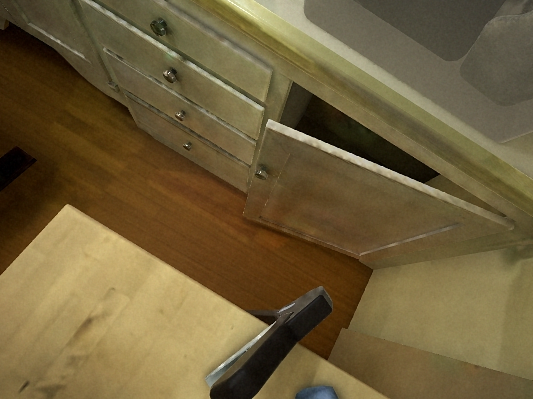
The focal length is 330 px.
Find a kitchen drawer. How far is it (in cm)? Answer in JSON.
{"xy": [147, 57], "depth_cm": 75.3}
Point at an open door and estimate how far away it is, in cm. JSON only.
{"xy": [411, 211], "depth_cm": 71.5}
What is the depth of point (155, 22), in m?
0.60
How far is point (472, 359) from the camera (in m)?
0.64
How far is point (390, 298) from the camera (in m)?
1.09
